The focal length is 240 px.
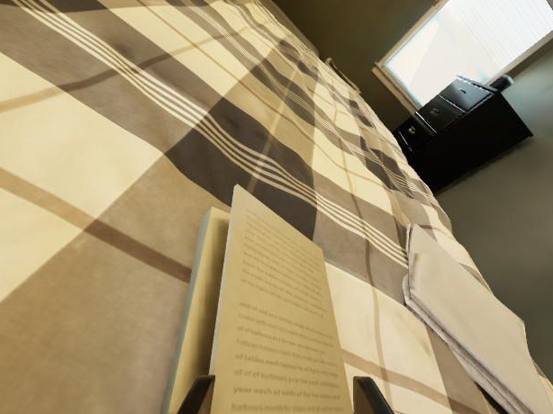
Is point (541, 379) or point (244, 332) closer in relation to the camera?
point (244, 332)

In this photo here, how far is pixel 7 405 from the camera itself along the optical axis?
7.7 centimetres

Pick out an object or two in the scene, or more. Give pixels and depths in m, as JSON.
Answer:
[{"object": "grey folded cloth", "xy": [450, 317], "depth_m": 0.275}]

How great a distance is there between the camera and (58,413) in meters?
0.084

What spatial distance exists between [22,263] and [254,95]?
13.30 inches

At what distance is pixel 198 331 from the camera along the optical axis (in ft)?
0.377

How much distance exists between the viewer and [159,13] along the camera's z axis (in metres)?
0.328

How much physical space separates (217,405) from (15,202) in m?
0.125

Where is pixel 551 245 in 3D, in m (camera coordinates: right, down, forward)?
(1.543, 0.208, 1.318)

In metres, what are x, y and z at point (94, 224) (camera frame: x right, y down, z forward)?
(-0.097, 0.009, 0.126)

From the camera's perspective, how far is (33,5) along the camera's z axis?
0.202 m

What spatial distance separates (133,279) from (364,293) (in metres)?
0.195

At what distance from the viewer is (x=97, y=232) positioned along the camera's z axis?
125 mm

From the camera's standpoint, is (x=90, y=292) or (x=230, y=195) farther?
(x=230, y=195)

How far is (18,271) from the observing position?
3.72 inches

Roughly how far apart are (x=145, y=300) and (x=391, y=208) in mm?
378

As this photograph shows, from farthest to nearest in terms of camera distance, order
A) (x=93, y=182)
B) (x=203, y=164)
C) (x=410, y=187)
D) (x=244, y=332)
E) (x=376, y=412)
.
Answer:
(x=410, y=187) > (x=203, y=164) > (x=93, y=182) > (x=244, y=332) > (x=376, y=412)

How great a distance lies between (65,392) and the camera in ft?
0.287
